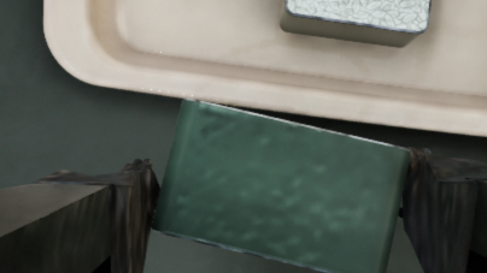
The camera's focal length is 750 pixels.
How broad is the green block at pixel <329, 191>? Answer: 0.021 metres
Before I go further, how long is the green block at pixel <329, 191>? Answer: 0.036 metres
How far away does the green block at pixel <329, 191> sit from the point where this was shot? Answer: 0.115 metres
